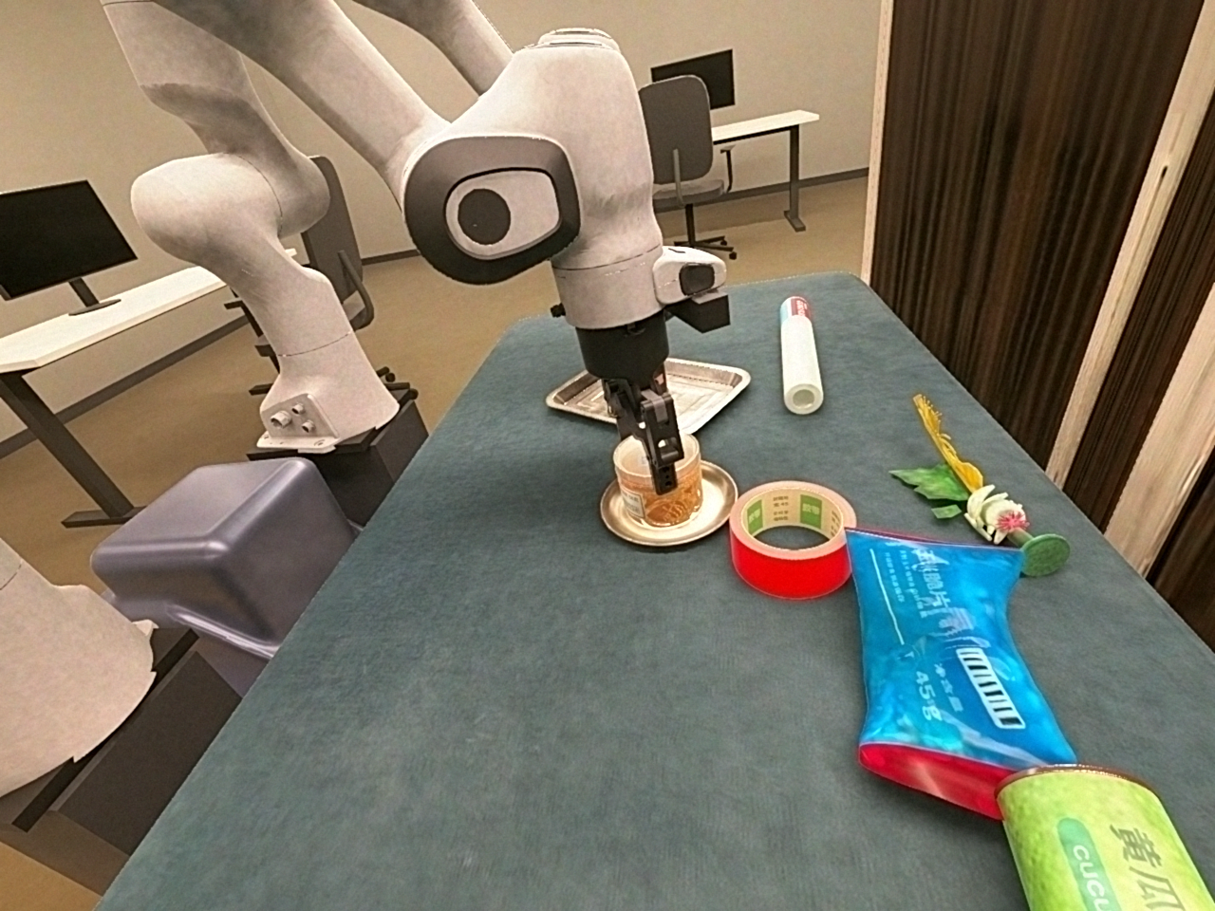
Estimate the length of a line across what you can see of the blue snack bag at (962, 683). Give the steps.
Physical span ~ 16.1 cm
Edge pixels: (953, 543), (971, 809)
Span in pixels = sqrt((971 - 953)**2 + (809 - 543)**2) = 267 px
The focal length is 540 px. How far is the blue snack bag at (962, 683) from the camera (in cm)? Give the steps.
Distance from the camera = focal length * physical span / span in pixels = 540 * 16.1 / 267 = 32.6 cm
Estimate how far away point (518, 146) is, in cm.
32.6
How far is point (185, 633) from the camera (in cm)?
51.9
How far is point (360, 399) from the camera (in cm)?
81.4
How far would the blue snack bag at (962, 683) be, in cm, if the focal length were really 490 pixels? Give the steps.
Distance from the camera = focal length * physical span / span in pixels = 490 * 16.1 / 267 = 29.5 cm
